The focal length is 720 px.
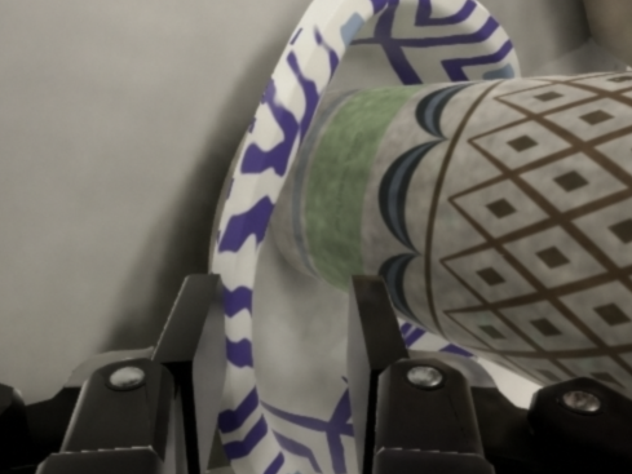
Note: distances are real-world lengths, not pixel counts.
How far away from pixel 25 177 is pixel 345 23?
0.241 feet

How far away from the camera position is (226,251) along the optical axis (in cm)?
14.2

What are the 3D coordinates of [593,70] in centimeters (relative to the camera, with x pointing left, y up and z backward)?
(-14.7, 8.8, -38.4)

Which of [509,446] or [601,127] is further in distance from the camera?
[601,127]

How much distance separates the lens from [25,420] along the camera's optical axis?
8.9 cm

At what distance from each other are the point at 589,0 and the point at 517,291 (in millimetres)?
248

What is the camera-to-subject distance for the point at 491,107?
0.158 metres

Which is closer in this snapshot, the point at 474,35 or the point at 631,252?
the point at 631,252

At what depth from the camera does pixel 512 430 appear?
0.093 meters

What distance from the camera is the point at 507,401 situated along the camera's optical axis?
0.327 feet

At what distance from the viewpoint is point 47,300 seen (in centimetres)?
14.9

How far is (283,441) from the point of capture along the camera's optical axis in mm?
177

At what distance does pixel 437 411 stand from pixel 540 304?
6.2 cm

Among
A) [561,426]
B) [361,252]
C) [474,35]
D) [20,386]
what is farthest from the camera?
[474,35]

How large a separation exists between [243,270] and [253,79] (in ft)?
0.199

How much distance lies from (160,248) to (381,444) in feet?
0.338

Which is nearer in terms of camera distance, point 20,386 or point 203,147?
point 20,386

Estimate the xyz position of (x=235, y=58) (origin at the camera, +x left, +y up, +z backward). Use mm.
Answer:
(20, 44, -178)

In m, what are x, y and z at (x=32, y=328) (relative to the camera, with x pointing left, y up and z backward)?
(0.059, -0.019, -0.148)

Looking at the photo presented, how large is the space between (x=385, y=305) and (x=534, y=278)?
3.6 centimetres

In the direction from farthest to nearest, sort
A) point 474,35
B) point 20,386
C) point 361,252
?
point 474,35 → point 361,252 → point 20,386

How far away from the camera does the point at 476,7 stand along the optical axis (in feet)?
0.663

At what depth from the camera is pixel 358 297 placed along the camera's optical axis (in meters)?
0.125
